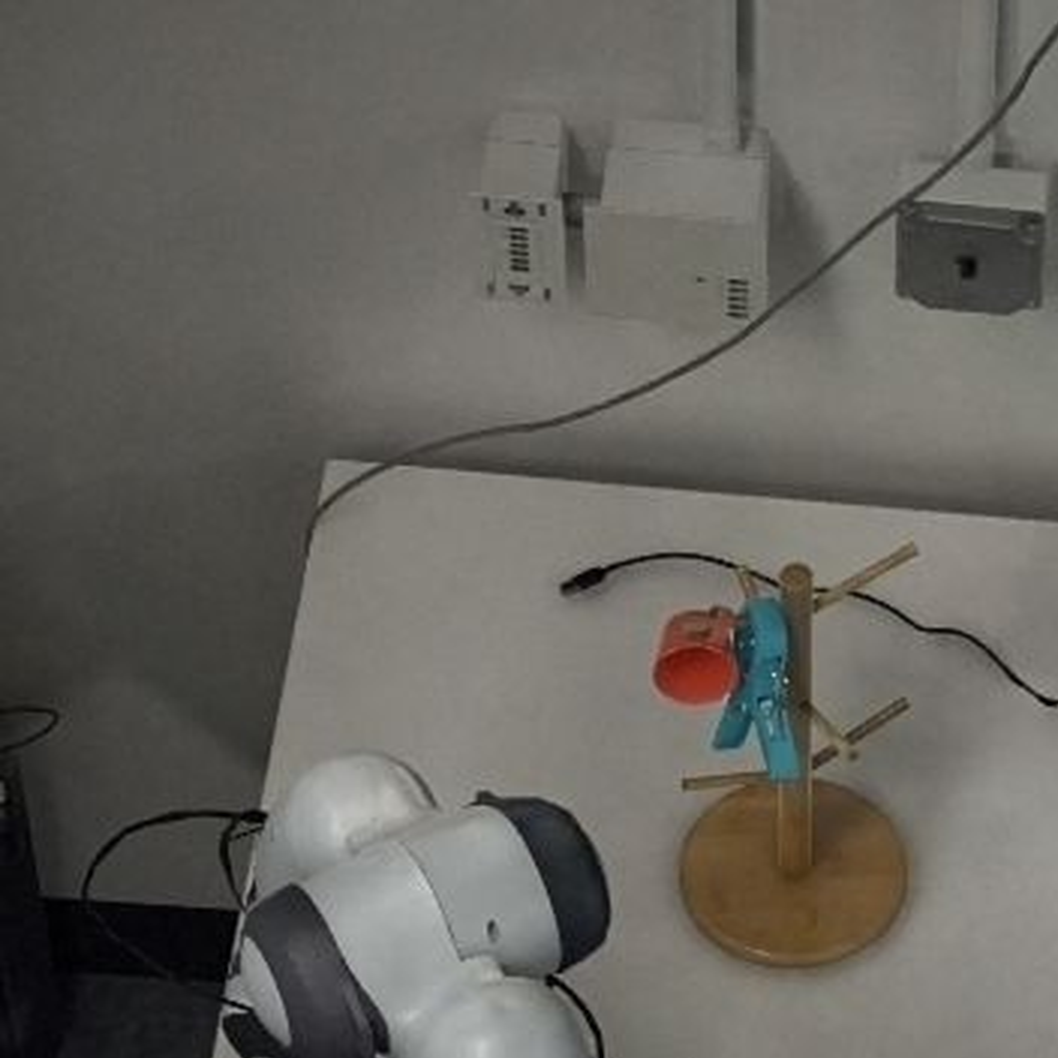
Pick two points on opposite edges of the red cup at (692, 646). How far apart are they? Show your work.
Physical size ≈ 6.7 cm
Edge pixels: (689, 610), (699, 706)
Size in pixels = sqrt((699 - 689)^2 + (706 - 610)^2) = 97 px
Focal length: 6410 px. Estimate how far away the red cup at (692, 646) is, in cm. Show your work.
Distance from the camera = focal length * physical size / size in pixels = 6410 * 6.7 / 97 = 442.8 cm
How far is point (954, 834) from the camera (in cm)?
459.7
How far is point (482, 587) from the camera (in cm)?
470.8
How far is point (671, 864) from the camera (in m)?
4.570
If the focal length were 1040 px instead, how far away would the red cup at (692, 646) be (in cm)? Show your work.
Distance from the camera = focal length * physical size / size in pixels = 1040 * 6.7 / 97 = 71.8 cm
